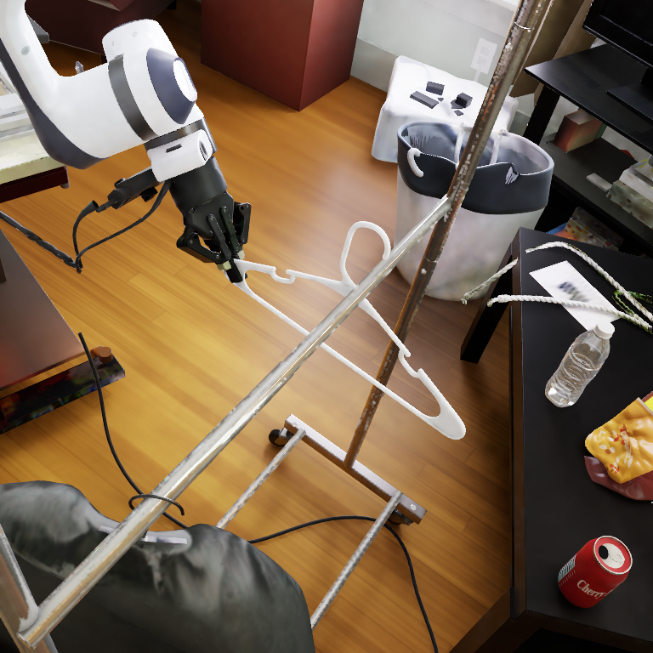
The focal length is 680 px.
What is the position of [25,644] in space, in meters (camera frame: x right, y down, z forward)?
(-0.226, 0.239, 0.514)

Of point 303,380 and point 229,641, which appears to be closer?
point 229,641

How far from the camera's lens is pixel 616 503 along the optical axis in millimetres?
1150

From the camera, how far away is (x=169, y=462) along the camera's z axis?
155.8 cm

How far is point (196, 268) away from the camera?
77.90 inches

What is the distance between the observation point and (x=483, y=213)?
6.044ft

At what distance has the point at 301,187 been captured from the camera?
90.87 inches

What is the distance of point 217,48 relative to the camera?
8.743ft

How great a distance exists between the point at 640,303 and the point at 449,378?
536 mm

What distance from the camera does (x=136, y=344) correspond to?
1764mm

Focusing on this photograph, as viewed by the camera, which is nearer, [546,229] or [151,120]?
[151,120]

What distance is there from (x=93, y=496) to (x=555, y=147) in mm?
1742

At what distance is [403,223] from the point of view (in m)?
1.965

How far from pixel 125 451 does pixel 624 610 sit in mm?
1059

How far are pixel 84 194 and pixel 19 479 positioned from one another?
982 millimetres

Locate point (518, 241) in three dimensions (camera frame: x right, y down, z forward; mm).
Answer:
(443, -196, 1583)

